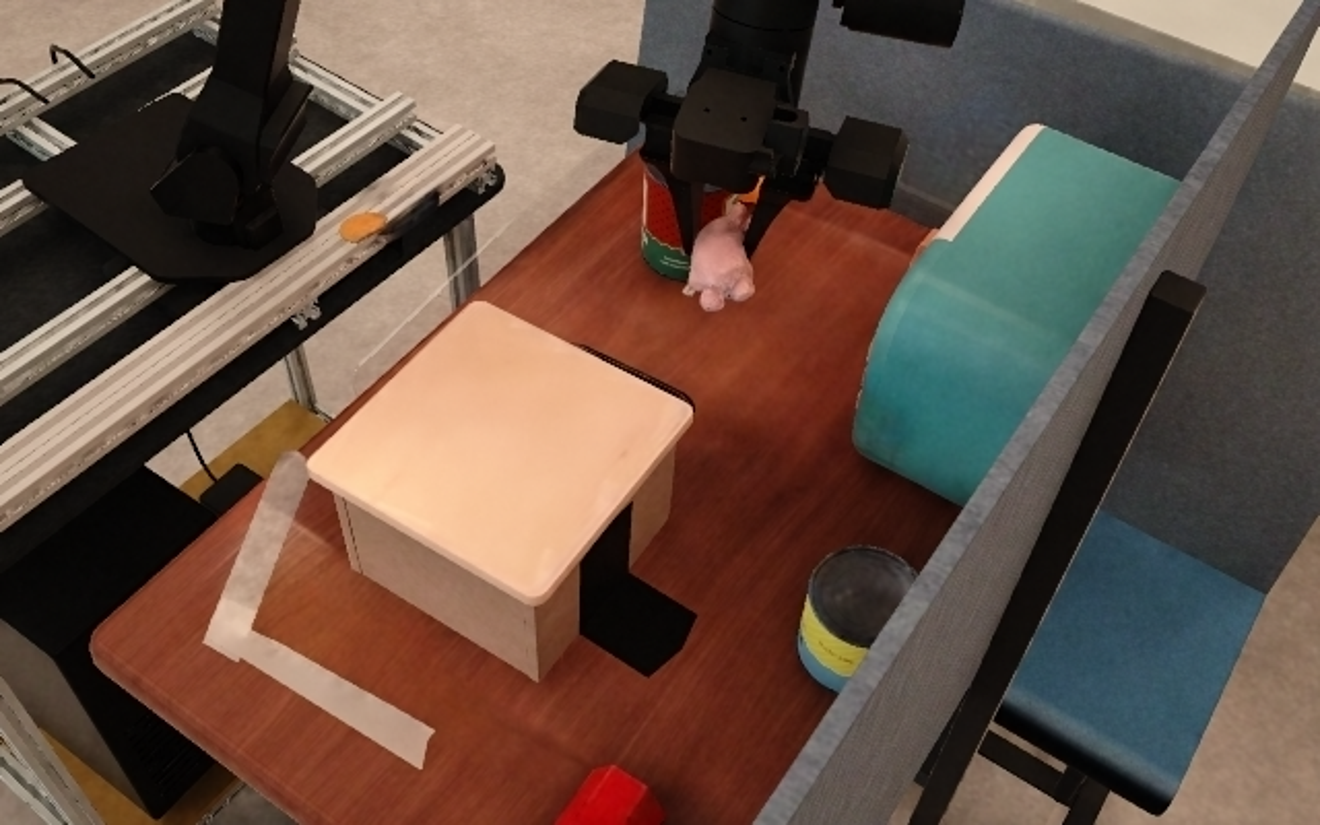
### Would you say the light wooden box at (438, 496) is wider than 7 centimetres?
yes

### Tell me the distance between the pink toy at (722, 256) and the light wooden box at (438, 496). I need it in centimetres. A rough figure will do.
22

